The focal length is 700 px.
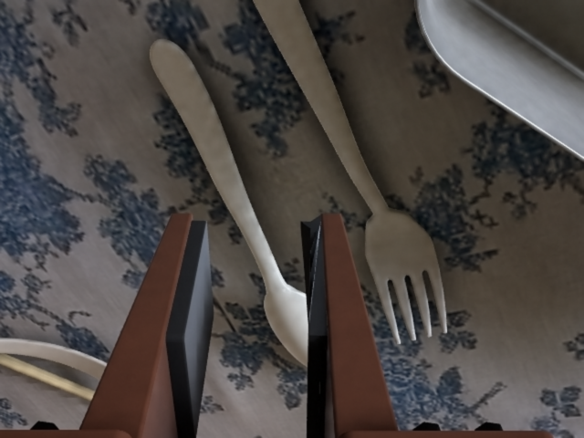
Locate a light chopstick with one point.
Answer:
[71, 385]

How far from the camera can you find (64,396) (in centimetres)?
35.5

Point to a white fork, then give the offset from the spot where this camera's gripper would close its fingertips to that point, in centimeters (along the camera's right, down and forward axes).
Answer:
[285, 22], offset (0.5, -7.1, 6.5)

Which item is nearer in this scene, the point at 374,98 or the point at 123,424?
the point at 123,424

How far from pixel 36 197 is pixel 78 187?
0.066 feet

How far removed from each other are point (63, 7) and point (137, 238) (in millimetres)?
95

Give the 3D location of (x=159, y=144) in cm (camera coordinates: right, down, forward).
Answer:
(-4.9, -2.7, 25.6)

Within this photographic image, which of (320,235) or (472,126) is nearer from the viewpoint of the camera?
(320,235)

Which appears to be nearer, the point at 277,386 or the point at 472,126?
the point at 472,126

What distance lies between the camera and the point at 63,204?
0.918 feet

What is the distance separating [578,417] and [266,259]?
16.0cm

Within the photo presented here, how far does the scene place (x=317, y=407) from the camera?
0.12 m

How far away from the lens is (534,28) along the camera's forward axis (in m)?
0.21

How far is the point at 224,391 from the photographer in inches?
13.06

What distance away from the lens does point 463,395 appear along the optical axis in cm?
30.9

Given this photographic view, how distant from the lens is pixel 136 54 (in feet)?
0.77

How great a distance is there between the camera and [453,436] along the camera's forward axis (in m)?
0.09

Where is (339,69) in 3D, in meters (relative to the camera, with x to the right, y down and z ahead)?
(0.016, -0.048, 0.227)

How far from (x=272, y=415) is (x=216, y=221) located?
0.12 m
